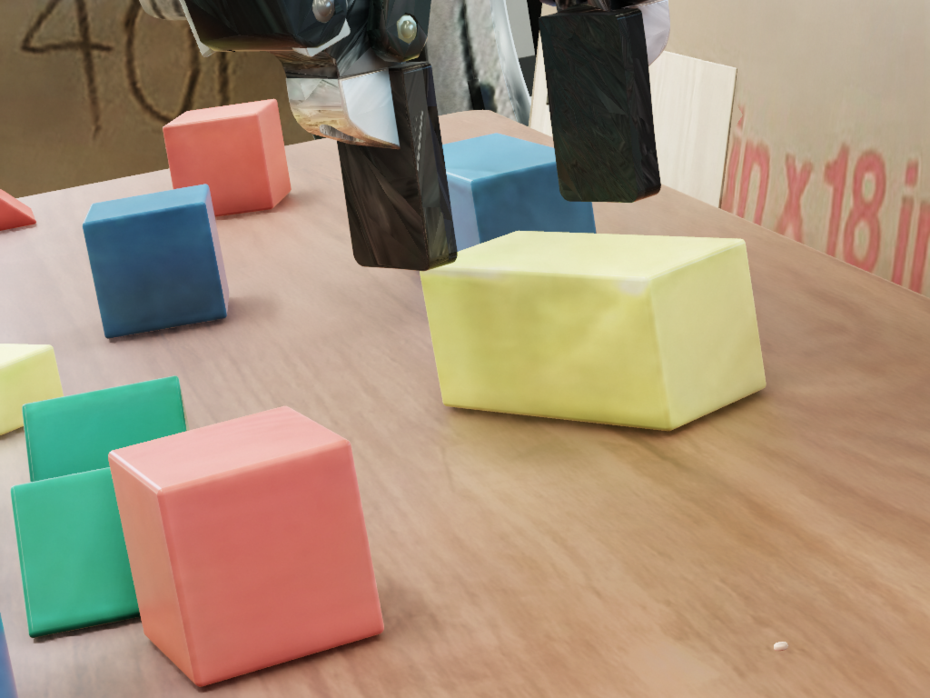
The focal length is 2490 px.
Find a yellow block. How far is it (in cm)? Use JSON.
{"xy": [612, 304], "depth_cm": 44.6}
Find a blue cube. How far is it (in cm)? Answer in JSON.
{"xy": [173, 276], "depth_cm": 59.9}
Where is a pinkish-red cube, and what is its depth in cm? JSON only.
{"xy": [238, 591], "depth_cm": 35.7}
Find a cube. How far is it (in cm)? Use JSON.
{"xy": [193, 141], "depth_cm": 74.3}
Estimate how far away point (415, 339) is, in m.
0.551
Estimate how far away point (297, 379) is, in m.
0.533
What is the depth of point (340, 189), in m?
0.764
